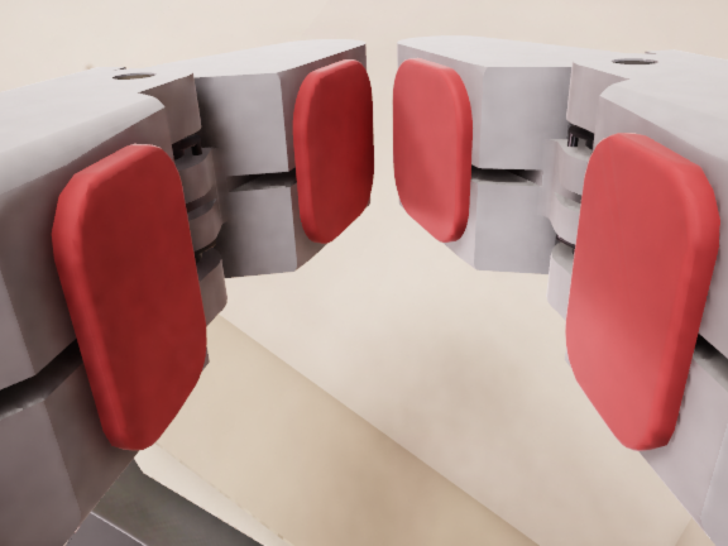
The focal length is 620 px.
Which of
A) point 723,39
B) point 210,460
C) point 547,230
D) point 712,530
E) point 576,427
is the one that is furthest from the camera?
point 723,39

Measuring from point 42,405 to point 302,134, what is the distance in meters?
0.061

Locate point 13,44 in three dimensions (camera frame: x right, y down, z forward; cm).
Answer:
(-15.6, -10.2, 27.7)

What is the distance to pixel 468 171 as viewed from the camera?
0.102 m

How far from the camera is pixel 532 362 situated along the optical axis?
24.3cm

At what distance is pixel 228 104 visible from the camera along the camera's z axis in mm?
96

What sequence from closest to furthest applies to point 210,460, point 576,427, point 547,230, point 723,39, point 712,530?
1. point 712,530
2. point 547,230
3. point 210,460
4. point 576,427
5. point 723,39

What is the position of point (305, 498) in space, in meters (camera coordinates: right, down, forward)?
(-0.021, 0.079, 0.217)

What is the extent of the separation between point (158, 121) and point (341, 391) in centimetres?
18.6

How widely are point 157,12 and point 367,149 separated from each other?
7.78 inches

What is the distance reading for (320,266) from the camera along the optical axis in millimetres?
253

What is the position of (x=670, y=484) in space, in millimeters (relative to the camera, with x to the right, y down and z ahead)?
(30, 21, 61)

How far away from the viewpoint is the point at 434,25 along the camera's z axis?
27.0 centimetres

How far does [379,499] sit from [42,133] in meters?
0.195

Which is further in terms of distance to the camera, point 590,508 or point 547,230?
point 590,508

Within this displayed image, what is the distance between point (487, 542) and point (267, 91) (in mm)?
191

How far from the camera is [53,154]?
54 millimetres

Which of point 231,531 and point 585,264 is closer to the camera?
point 585,264

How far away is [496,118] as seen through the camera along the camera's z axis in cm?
9.6

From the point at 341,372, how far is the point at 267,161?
0.512 ft

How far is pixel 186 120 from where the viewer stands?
0.086 metres

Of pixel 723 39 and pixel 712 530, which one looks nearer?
pixel 712 530

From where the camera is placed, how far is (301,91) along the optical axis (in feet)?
0.331
